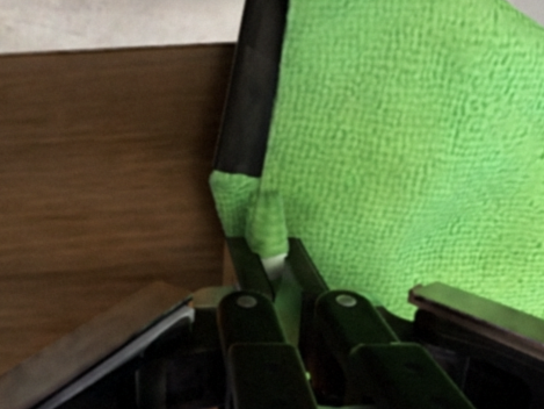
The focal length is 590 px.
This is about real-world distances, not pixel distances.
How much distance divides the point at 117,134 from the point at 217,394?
8.0cm

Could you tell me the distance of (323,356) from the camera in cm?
12.9

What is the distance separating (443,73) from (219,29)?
731 millimetres

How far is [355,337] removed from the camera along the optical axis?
4.53 inches

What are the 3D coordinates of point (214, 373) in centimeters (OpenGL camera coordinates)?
(-1.2, -3.5, -11.9)

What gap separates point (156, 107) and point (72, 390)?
0.094 m

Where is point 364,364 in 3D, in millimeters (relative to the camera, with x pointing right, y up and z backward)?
(15, -27, -103)

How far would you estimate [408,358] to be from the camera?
103mm

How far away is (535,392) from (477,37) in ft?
0.286

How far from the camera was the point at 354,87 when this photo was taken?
0.159 meters

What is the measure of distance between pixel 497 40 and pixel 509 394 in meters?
0.086

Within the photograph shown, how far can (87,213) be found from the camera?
16.8cm

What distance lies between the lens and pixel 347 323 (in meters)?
0.120

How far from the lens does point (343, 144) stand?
16.3 cm

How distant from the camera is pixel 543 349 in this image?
0.112m

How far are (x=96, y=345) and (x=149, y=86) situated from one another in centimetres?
8.7

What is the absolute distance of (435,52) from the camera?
0.160 metres

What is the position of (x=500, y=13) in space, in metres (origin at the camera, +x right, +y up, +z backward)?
(0.055, 0.047, -0.161)
